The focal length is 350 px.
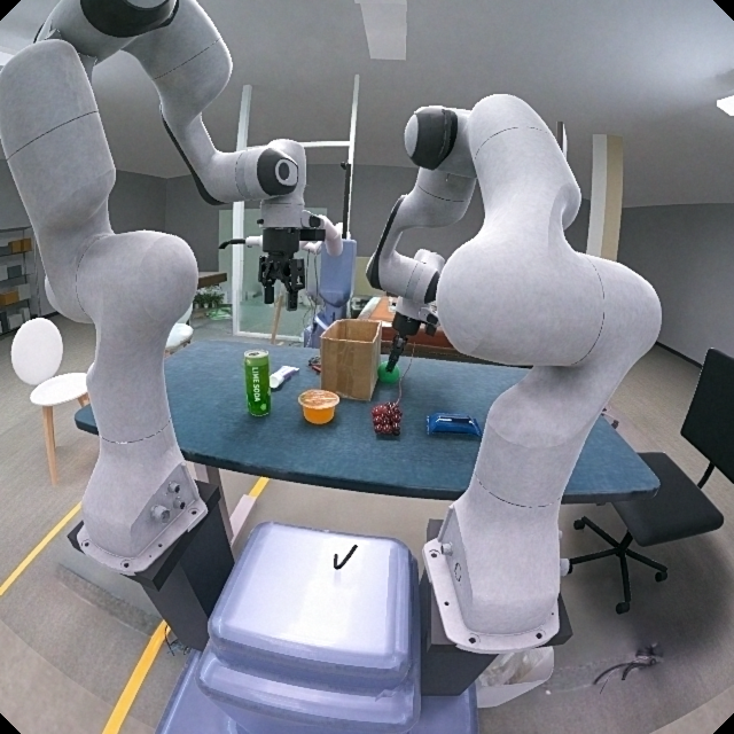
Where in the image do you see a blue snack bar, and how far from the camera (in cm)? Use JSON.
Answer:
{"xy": [447, 423], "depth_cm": 72.8}

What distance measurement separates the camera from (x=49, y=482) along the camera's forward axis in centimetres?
126.4

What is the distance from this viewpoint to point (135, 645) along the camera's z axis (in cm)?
69.3

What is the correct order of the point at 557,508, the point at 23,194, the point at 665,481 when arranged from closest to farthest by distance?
1. the point at 23,194
2. the point at 557,508
3. the point at 665,481

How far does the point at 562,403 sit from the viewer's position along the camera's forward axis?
0.292 meters

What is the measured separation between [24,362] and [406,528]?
2148 millimetres

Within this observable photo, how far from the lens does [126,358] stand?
1.044 ft

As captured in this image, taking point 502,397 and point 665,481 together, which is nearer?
point 502,397

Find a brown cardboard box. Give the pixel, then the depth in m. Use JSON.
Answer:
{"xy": [360, 350], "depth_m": 0.832}

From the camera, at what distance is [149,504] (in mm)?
358

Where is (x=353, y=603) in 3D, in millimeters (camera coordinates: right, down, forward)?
(-15, 262, 322)

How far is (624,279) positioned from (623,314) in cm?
3.7

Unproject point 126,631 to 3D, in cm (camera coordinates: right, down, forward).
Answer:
(-81.1, 89.2, 72.7)

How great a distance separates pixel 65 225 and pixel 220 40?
0.304 m

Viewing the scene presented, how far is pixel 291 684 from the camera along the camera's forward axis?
268mm

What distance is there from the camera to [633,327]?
0.812 feet

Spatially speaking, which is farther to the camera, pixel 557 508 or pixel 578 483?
pixel 578 483

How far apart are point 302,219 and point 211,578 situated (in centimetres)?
68.2

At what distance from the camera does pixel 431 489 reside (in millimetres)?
570

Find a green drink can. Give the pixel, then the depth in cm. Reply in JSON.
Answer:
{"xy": [255, 403], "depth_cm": 74.9}
